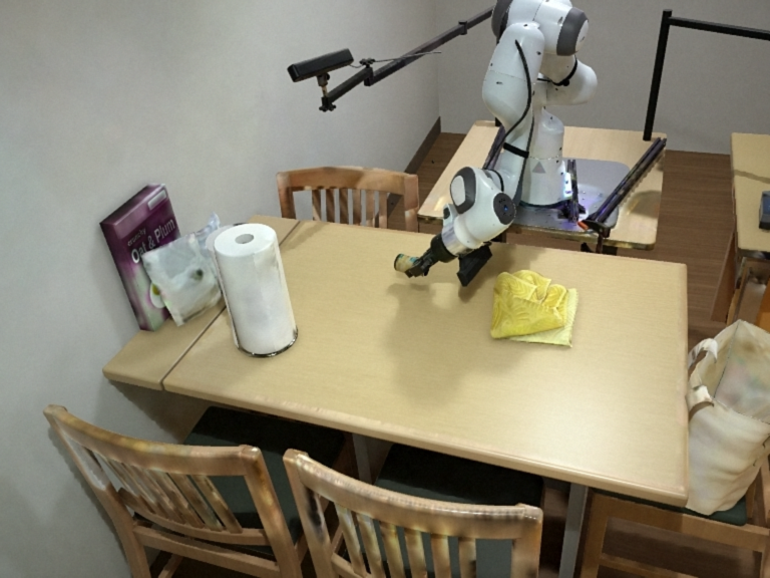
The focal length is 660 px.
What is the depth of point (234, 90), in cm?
199.7
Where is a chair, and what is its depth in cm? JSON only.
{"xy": [208, 487], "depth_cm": 129.2}
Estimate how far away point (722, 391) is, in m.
1.621
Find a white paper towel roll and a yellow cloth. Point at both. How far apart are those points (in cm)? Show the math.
White paper towel roll: at (263, 324), depth: about 151.4 cm
Yellow cloth: at (517, 306), depth: about 153.7 cm
Gap in the image plane: about 58.9 cm
Depth gap = 153.7 - 151.4 = 2.3 cm
Total distance = sqrt(gap in the image plane^2 + depth gap^2) = sqrt(58.9^2 + 2.3^2) = 58.9 cm
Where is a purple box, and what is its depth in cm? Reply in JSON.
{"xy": [120, 231], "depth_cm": 151.8}
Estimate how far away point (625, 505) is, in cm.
155.0
